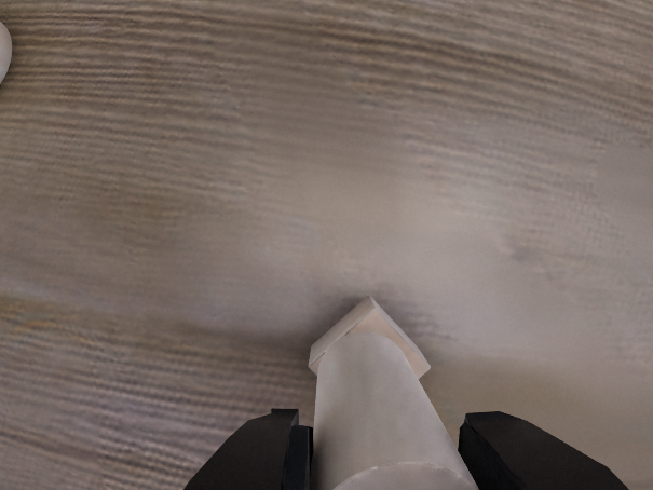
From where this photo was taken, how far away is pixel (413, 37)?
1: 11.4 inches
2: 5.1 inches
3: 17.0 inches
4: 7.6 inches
4
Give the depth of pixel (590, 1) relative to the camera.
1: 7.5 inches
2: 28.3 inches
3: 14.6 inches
1
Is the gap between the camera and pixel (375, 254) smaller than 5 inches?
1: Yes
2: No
2
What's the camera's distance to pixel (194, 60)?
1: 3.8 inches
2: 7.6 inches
2
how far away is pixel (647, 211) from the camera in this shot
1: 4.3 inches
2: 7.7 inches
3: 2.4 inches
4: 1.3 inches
2
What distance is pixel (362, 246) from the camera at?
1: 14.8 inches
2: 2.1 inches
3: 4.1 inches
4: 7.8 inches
4
